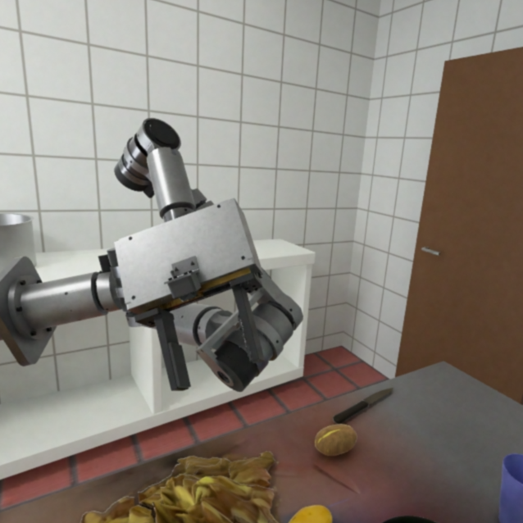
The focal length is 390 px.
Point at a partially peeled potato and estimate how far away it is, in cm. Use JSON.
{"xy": [345, 442], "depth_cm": 79.3}
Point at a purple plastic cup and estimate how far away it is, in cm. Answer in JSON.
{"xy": [522, 506], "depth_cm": 63.2}
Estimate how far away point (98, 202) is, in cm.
194.0
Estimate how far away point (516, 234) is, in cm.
187.1
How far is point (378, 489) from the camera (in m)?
0.732
